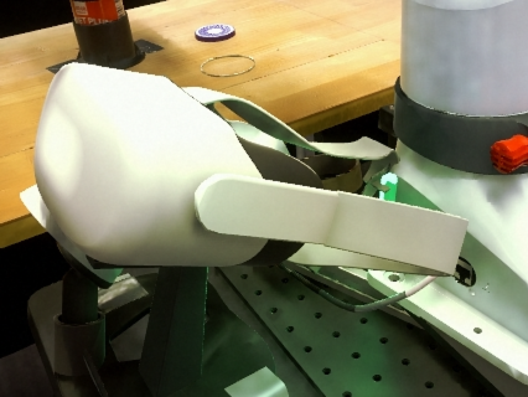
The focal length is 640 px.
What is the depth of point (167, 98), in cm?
36.6
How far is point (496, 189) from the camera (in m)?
0.413
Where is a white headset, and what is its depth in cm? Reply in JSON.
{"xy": [153, 164], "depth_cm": 31.1}
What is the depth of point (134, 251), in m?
0.322
